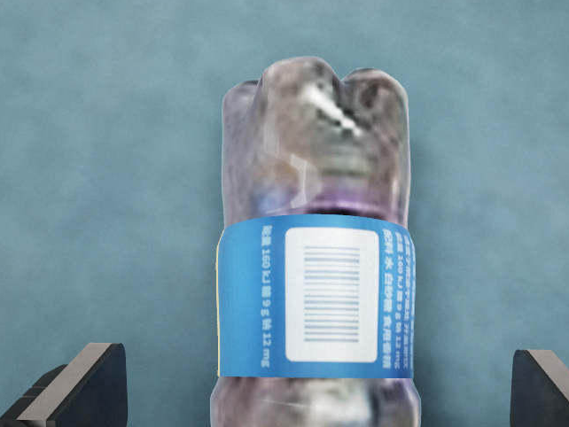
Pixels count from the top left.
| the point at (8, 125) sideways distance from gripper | 12 cm left |
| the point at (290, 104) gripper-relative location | 1 cm left, 6 cm up, 3 cm forward |
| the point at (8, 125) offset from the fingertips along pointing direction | 9 cm |
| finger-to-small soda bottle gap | 3 cm |
